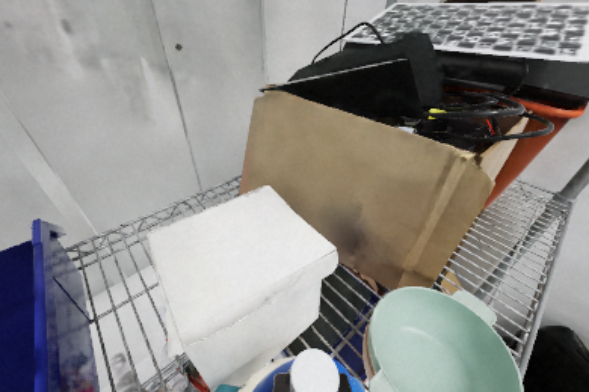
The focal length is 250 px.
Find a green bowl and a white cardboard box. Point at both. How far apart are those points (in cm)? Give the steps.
Green bowl: at (417, 358), depth ≈ 25.6 cm
White cardboard box: at (275, 260), depth ≈ 22.1 cm
Offset across the image ≈ 18.5 cm
Depth offset = 25.6 - 22.1 = 3.5 cm
Total distance = √(offset across the image² + depth offset²) = √(18.5² + 3.5²) = 18.8 cm
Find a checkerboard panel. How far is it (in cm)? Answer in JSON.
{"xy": [577, 39], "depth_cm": 28.6}
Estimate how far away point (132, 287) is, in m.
1.128
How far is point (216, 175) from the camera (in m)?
1.253
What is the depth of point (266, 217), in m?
0.265
